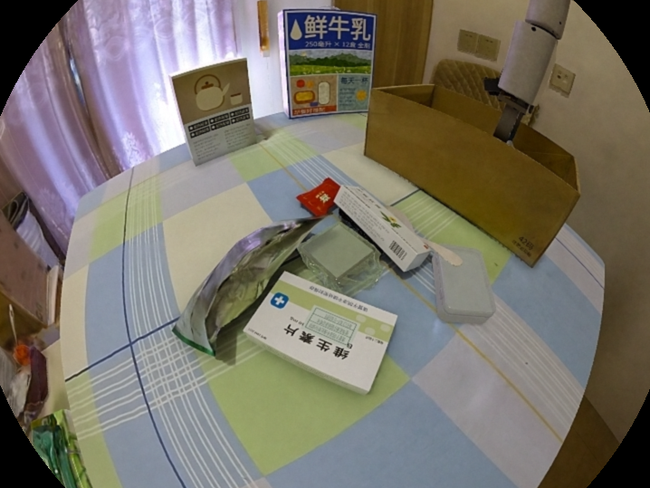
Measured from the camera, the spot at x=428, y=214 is 13 inches away.
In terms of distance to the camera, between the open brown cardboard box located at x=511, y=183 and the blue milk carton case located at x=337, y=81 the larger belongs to the blue milk carton case.
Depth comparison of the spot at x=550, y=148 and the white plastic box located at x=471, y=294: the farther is the spot at x=550, y=148.
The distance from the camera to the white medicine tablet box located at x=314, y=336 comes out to 7 inches.
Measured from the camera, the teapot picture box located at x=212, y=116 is 14 inches away.
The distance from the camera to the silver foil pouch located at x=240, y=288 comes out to 8 inches.
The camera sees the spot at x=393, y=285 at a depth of 10 inches.
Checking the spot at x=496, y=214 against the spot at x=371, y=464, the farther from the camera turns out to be the spot at x=496, y=214.
